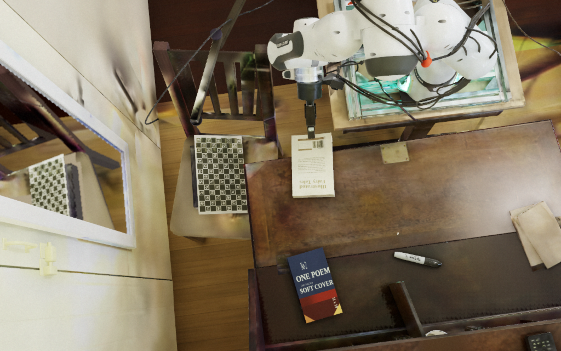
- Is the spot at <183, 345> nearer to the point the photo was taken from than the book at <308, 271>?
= no
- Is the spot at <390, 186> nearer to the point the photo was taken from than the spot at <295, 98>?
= yes
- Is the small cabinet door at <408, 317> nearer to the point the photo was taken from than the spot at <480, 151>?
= yes
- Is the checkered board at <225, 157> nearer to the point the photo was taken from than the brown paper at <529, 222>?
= no
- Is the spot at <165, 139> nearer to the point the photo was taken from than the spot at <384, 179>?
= no
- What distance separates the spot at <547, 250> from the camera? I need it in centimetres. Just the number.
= 160
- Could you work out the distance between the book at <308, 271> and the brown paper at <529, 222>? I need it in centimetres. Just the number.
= 66
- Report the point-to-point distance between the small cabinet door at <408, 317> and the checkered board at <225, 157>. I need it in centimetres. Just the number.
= 91
